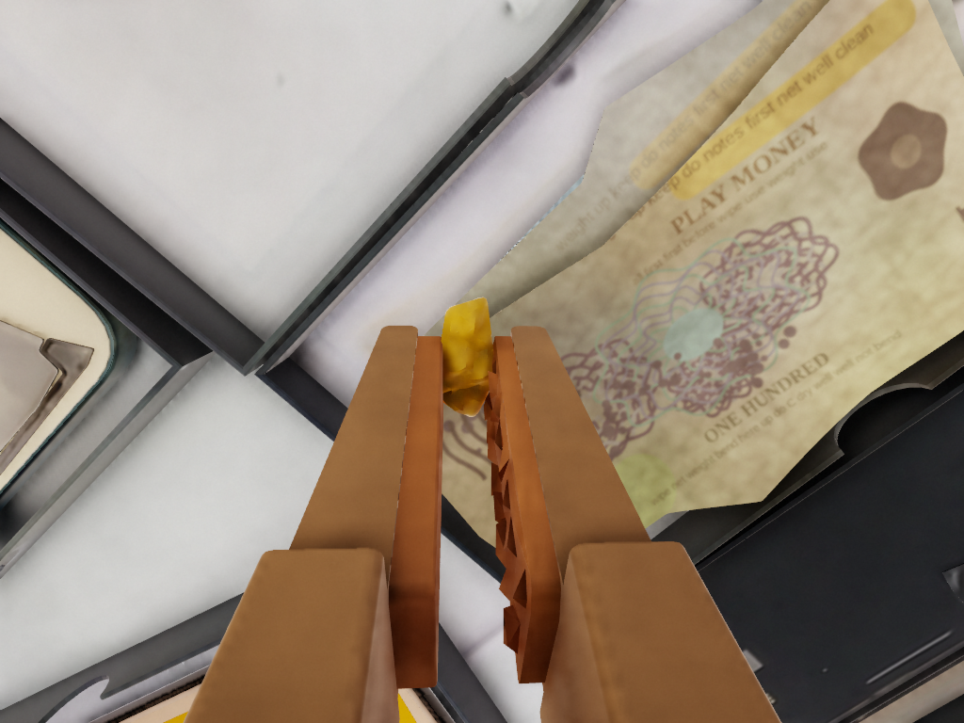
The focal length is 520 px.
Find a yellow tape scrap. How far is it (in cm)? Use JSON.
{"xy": [460, 321], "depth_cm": 5.8}
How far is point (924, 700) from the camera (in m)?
0.15
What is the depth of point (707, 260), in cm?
10.9
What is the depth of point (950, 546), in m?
0.13
